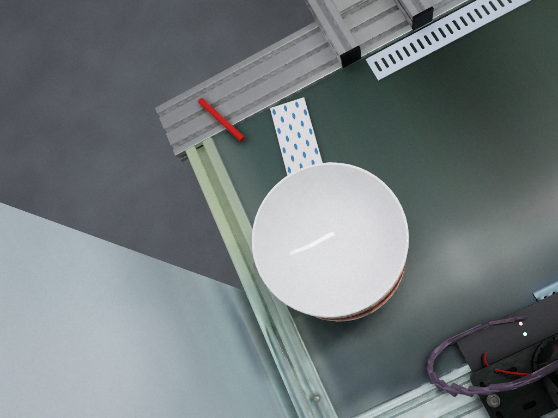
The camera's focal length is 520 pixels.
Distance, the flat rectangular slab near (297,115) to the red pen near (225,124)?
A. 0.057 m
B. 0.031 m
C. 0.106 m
C.

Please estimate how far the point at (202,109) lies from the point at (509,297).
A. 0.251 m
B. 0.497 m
B.

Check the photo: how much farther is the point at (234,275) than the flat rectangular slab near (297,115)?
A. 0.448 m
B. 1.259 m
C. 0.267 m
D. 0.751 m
D.

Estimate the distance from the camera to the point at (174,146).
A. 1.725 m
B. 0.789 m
B.

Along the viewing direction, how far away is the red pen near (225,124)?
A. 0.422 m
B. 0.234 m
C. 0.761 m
C.

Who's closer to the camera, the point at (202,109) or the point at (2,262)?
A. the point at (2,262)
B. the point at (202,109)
A.

